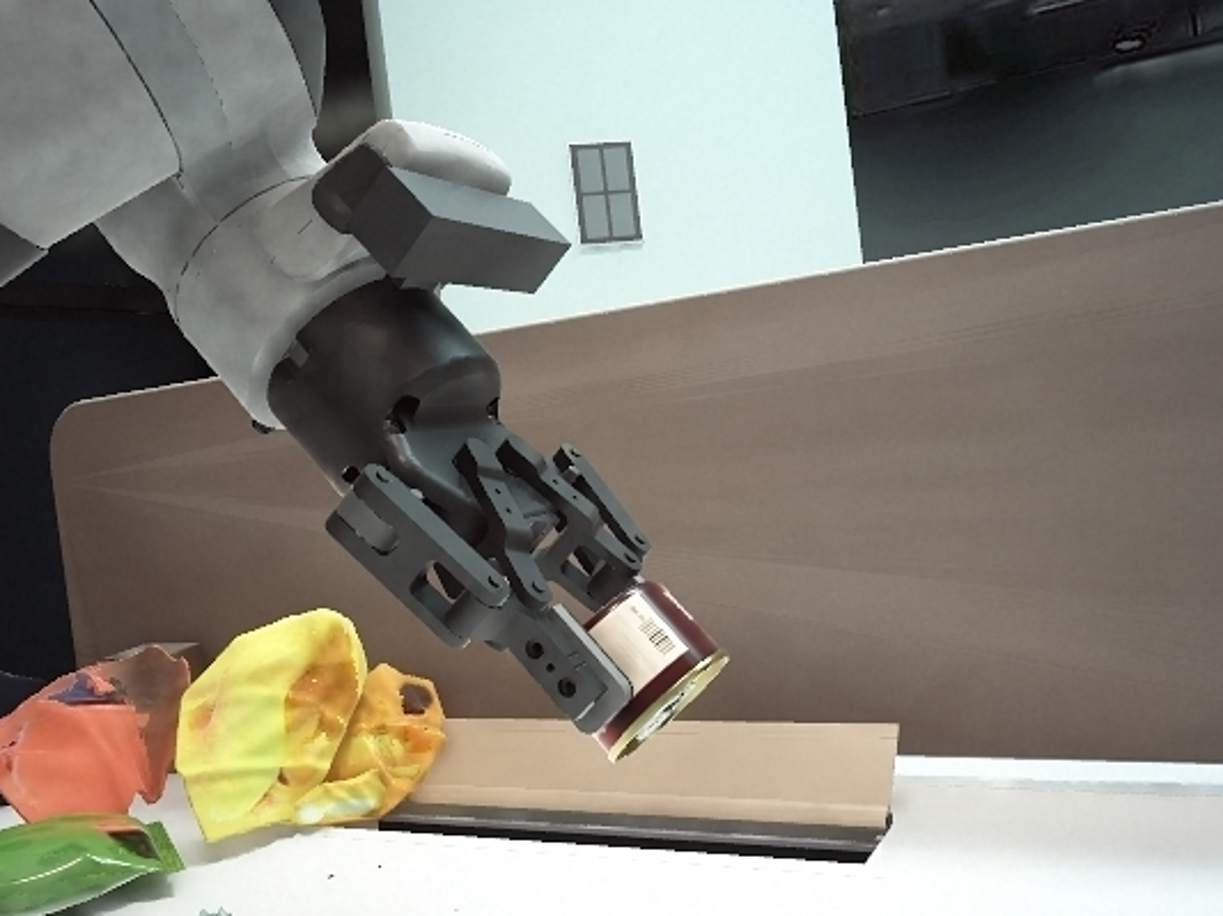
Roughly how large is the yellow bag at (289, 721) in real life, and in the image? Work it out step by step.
Actual size ≈ 19.5 cm
Endpoints: (177, 737), (438, 701)
Apparent size = √((438 - 177)² + (737 - 701)²) = 263 px
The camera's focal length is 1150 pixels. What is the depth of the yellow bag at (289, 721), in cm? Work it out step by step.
Distance = focal length · actual size / apparent size = 1150 · 19.5 / 263 = 85.3 cm
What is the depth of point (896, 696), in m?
0.750
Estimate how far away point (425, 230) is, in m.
0.363
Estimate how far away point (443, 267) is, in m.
0.387
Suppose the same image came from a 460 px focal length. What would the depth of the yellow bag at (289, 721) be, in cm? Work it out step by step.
Distance = focal length · actual size / apparent size = 460 · 19.5 / 263 = 34.1 cm
